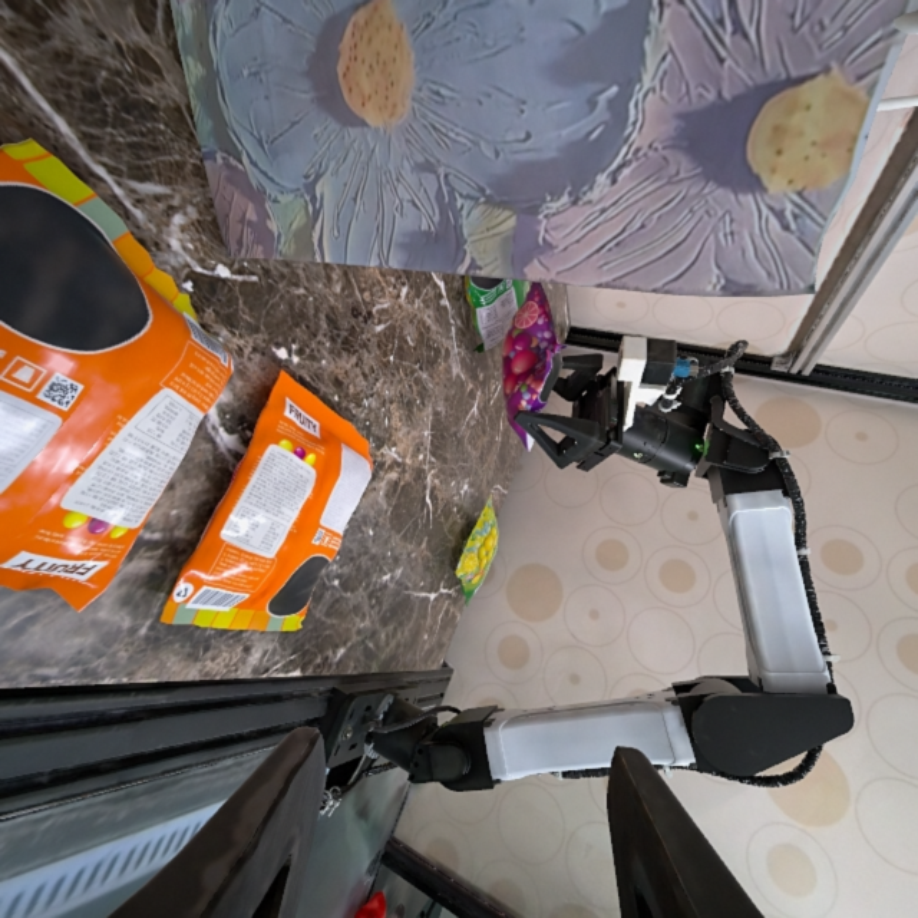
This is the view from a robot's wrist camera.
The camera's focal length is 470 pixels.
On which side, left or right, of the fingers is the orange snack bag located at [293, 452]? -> Left
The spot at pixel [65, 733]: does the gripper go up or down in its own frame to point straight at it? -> Down
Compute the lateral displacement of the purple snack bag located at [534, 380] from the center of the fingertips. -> Right by 48 millimetres
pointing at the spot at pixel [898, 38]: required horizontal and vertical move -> Right by 99 millimetres, up by 140 millimetres
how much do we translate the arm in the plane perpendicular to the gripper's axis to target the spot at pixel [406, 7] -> Left by 27 millimetres, up by 172 millimetres
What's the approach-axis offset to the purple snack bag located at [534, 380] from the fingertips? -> 393 millimetres
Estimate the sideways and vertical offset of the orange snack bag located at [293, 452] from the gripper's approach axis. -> Left by 120 millimetres, down by 16 millimetres
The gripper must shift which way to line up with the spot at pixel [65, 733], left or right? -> Left
